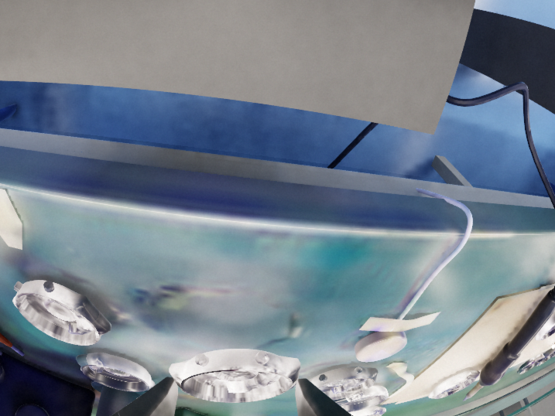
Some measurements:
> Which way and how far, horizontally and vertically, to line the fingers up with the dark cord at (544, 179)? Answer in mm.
203 mm right, 77 mm up.
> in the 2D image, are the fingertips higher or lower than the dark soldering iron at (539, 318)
Lower.
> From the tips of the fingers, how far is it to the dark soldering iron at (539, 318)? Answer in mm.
221 mm.
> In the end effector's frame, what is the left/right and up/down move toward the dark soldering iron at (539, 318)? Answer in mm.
218 mm right, 25 mm down.
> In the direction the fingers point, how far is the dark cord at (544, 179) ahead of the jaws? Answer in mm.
45 mm.
